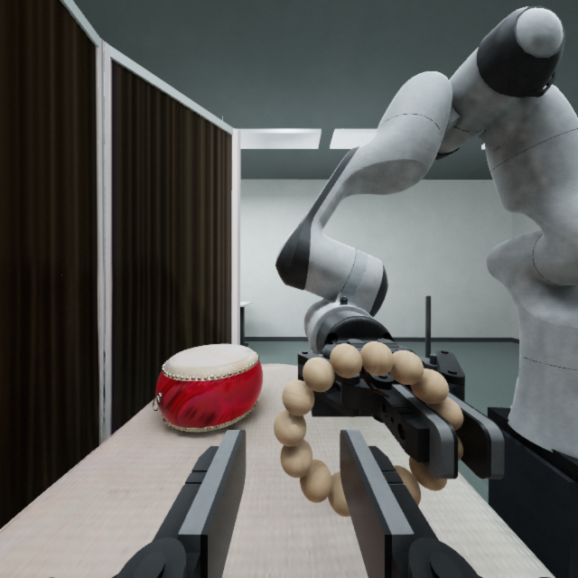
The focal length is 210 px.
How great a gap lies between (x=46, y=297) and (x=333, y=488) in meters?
0.754

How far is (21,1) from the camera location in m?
0.466

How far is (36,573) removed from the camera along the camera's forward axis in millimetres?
211

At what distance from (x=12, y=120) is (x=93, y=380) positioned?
0.673 metres

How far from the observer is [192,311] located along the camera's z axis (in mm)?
888

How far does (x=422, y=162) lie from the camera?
1.059ft

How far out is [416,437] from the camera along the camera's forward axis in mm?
87

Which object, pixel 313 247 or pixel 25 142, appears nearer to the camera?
pixel 313 247

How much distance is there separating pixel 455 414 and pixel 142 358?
0.916 metres

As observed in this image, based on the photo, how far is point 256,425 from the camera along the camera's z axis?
0.439 metres

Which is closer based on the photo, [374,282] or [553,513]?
[374,282]

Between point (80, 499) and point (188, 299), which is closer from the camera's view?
point (80, 499)

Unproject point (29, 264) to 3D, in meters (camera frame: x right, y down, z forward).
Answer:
(-0.599, -0.057, 0.480)

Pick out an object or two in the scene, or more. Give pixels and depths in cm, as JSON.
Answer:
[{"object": "wooden bead bracelet", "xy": [406, 374], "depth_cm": 8.9}, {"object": "drum", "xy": [219, 393], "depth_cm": 40.3}, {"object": "thin pole", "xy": [428, 325], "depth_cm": 100.6}]

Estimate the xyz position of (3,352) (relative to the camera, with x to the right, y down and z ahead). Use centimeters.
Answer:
(-59.8, 13.3, 43.6)

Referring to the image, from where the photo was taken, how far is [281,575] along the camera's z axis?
0.687ft

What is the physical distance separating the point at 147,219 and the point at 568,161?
105.4 cm

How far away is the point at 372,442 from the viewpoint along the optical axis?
393mm
